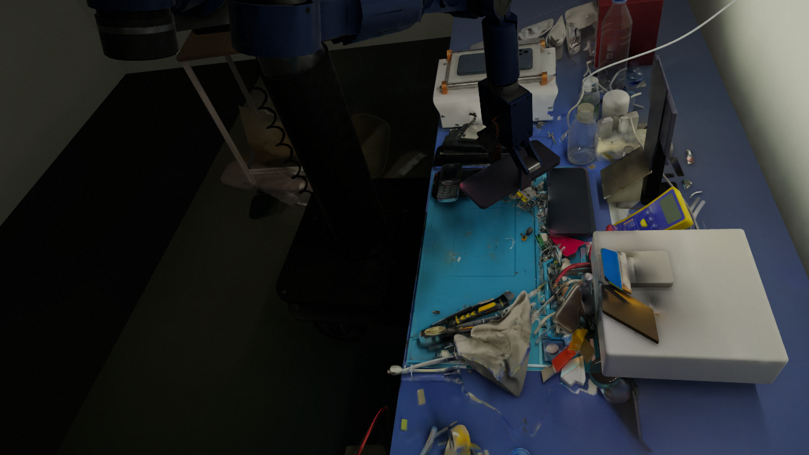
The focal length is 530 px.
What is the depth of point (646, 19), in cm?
116.0
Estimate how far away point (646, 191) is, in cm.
95.9
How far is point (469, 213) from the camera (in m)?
1.045
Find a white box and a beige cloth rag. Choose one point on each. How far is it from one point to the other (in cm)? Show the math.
White box: pixel (660, 270), depth ≈ 73.3 cm
Beige cloth rag: pixel (502, 356), depth ≈ 78.7 cm
Offset in the image plane ≈ 24.9 cm
Depth offset = 78.7 − 73.3 = 5.4 cm
Straight-line distance = √(offset in the image plane² + depth offset²) = √(24.9² + 5.4²) = 25.5 cm
